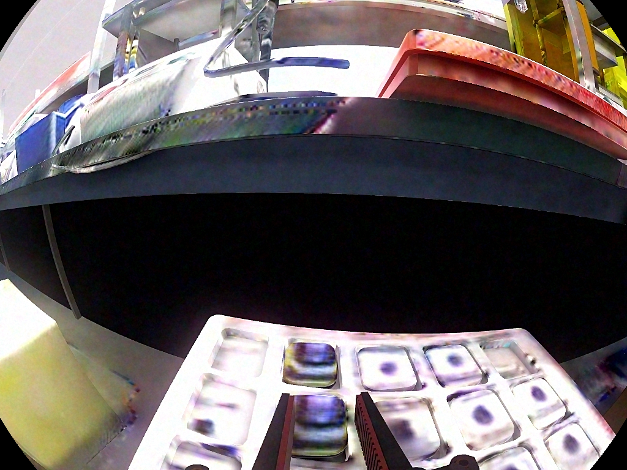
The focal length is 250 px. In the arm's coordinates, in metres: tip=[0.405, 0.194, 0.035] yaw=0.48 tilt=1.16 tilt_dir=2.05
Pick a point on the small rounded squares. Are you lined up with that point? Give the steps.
Small rounded squares: pixel (376, 374)
Going straight down, the gripper lands at: (324, 417)
Offset right in the image ≈ 0.041 m
Offset up in the image ≈ 0.038 m
Image right, in the arm's axes = (cos(yaw), sin(yaw)) = (cos(0.48), sin(0.48)) = (0.887, 0.462)
Image up, in the arm's axes = (-sin(yaw), cos(yaw)) = (-0.462, 0.887)
Move = offset right × image right + offset up × image up = 0.041 × (0.887, 0.462) + 0.038 × (-0.462, 0.887) = (0.019, 0.053) m
New position = tip + move = (0.405, 0.194) + (0.019, 0.053) = (0.424, 0.247) m
Length of the move = √(0.019² + 0.053²) = 0.056 m
Lined up (within 0.02 m)? 0.056 ≥ 0.02, so no
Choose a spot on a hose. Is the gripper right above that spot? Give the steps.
Hose: pixel (302, 63)
Going straight down, the gripper lands at: (324, 417)
Offset right in the image ≈ -0.019 m
Offset up in the image ≈ 0.136 m
Image right, in the arm's axes = (cos(yaw), sin(yaw)) = (cos(0.48), sin(0.48)) = (0.887, 0.462)
Image up, in the arm's axes = (-sin(yaw), cos(yaw)) = (-0.462, 0.887)
Move = offset right × image right + offset up × image up = -0.019 × (0.887, 0.462) + 0.136 × (-0.462, 0.887) = (-0.080, 0.112) m
New position = tip + move = (0.405, 0.194) + (-0.080, 0.112) = (0.325, 0.306) m
Length of the move = √((-0.080)² + 0.112²) = 0.138 m
Lined up (within 0.02 m)? 0.138 ≥ 0.02, so no
